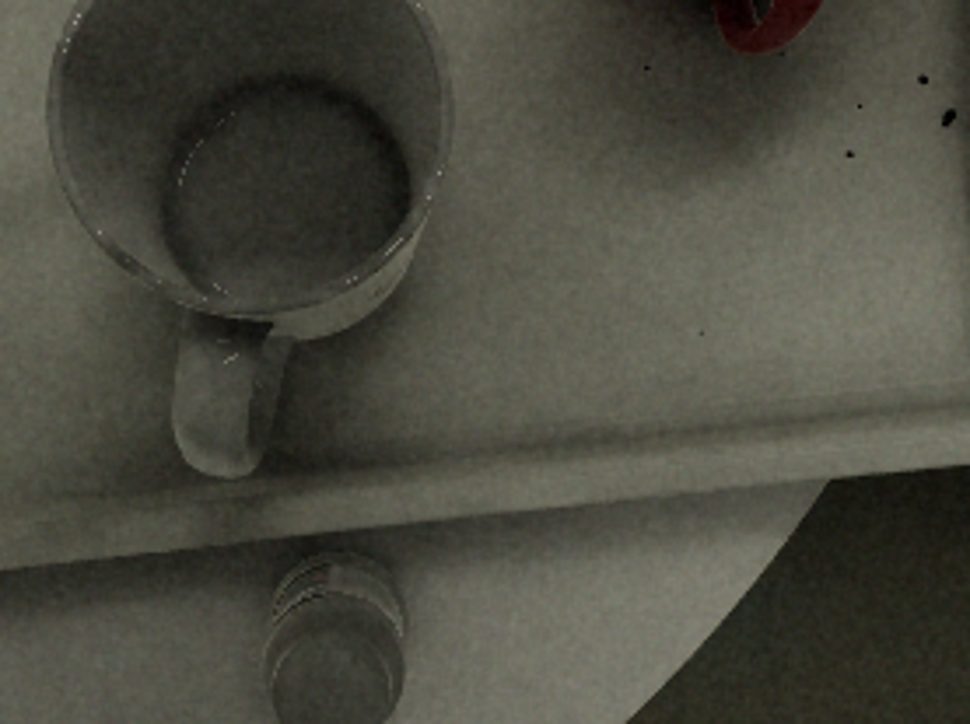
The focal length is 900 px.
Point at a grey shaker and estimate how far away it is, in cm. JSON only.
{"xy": [313, 599], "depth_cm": 23.4}
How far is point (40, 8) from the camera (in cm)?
27.2
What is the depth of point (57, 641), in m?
0.281
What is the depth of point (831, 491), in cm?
101.7
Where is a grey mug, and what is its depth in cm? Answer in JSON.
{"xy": [271, 155], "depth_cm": 26.8}
